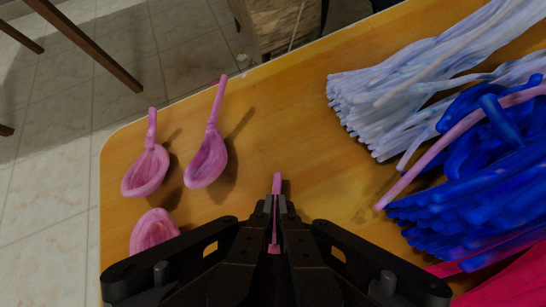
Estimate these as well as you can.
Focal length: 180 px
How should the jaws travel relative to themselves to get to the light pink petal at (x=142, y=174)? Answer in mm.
Move 145 millimeters to the left, 16 millimeters up and 47 millimeters forward.
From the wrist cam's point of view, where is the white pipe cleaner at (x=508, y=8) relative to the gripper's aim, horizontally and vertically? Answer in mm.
Approximately 232 millimeters to the right and 184 millimeters up.
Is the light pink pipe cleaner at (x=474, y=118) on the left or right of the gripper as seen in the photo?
Pretty sure it's right.
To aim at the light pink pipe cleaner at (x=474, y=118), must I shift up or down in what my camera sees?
Shift up, then it points at the light pink pipe cleaner at (x=474, y=118).
